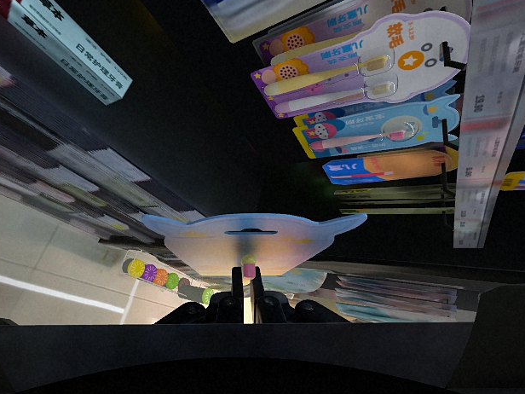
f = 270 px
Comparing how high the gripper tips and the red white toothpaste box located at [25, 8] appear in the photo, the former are lower.
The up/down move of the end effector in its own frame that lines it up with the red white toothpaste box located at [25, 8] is 23.7 cm up.
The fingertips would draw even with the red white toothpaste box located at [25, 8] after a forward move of 19.7 cm.
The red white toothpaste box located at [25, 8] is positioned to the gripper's left.
